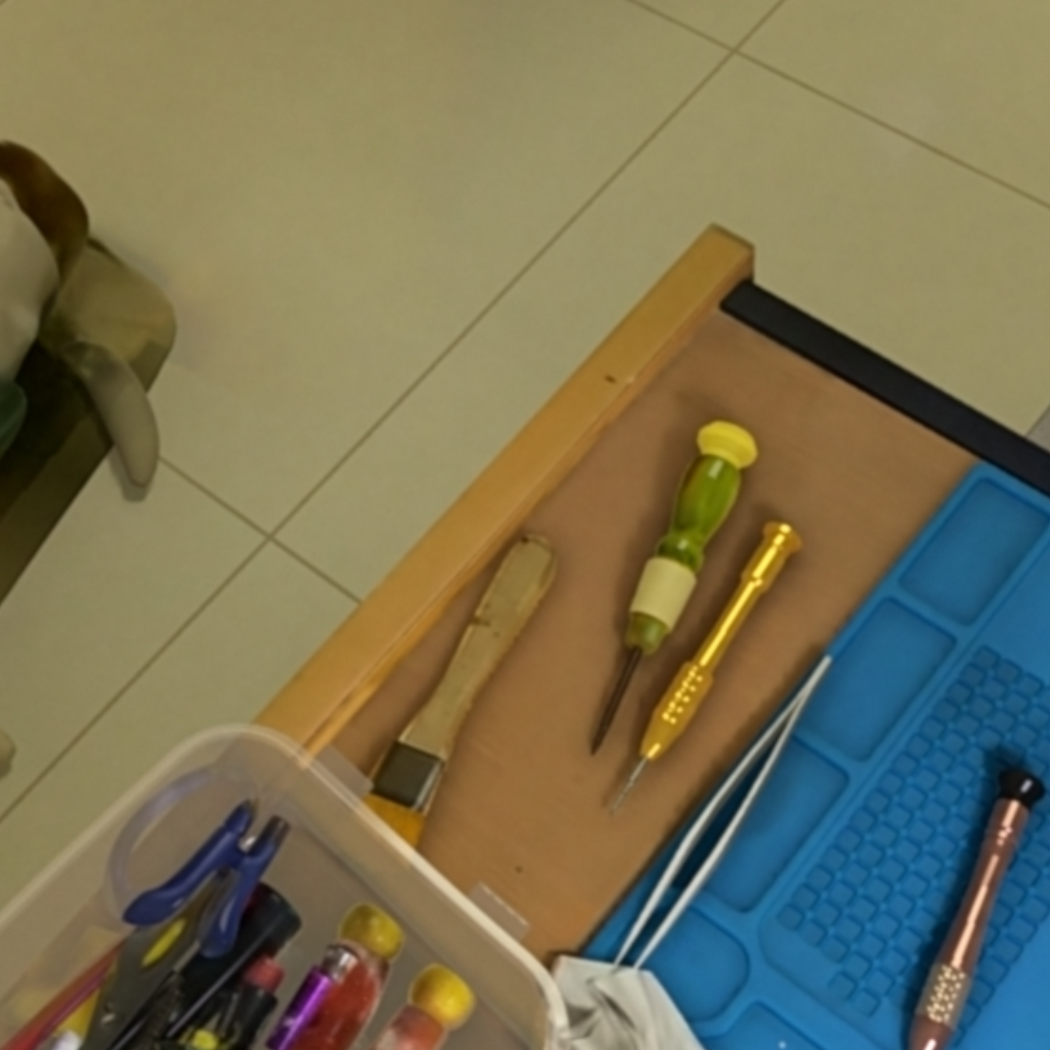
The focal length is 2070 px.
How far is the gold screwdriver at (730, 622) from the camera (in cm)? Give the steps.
True size ~ 10.2 cm
Opposite edges: (634, 784), (788, 527)
Size in the image = sqrt((788 - 634)**2 + (784 - 527)**2) = 300 px
Distance from the camera = focal length * true size / size in the image = 2070 * 10.2 / 300 = 70.4 cm
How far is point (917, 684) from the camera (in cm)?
66.0
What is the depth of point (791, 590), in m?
0.687
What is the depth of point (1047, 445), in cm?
123.1
